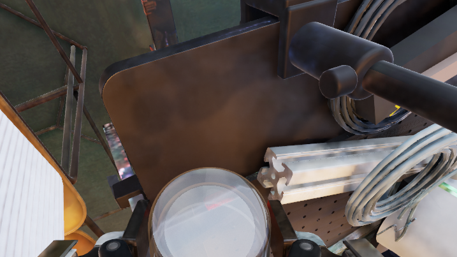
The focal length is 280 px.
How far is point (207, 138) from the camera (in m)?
0.244
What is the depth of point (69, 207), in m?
0.326
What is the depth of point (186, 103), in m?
0.216
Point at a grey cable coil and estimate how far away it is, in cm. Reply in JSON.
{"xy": [391, 165], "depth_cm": 24.5}
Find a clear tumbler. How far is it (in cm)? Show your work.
Pixel: (225, 222)
Edge pixels: (148, 232), (270, 232)
Size in the image = 270 - 148 = 122 px
Physical size: about 5.6 cm
Distance from the camera = focal length * physical size / size in the image = 280 * 5.6 / 122 = 12.9 cm
